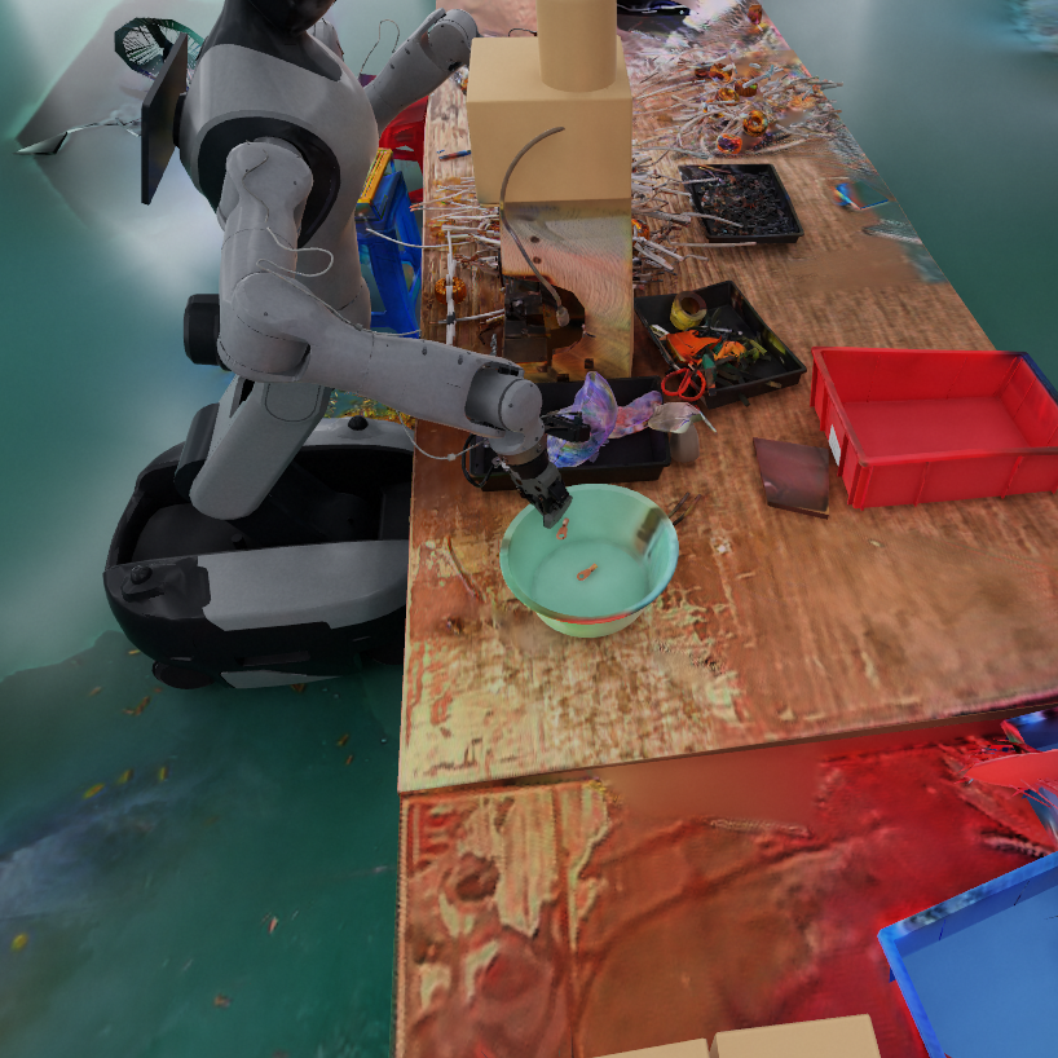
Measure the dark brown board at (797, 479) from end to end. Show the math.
Physical size ≈ 12.3 cm
Edges: (760, 473), (829, 484)
Apparent size = sqrt((829 - 760)^2 + (484 - 473)^2) = 70 px
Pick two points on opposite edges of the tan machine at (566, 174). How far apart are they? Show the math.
Physical size ≈ 25.7 cm
Edges: (474, 181), (630, 170)
Apparent size = sqrt((630 - 474)^2 + (181 - 170)^2) = 156 px
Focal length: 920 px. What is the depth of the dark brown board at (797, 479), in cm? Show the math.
Distance from the camera = focal length * physical size / apparent size = 920 * 12.3 / 70 = 161.7 cm
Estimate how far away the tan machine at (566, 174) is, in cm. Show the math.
Distance from the camera = focal length * physical size / apparent size = 920 * 25.7 / 156 = 151.6 cm
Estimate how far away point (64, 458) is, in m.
2.638
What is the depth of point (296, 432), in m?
1.809
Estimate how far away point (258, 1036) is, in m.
1.626
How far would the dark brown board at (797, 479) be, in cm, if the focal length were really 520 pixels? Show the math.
Distance from the camera = focal length * physical size / apparent size = 520 * 12.3 / 70 = 91.4 cm
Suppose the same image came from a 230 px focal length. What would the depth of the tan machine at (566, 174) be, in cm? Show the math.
Distance from the camera = focal length * physical size / apparent size = 230 * 25.7 / 156 = 37.9 cm
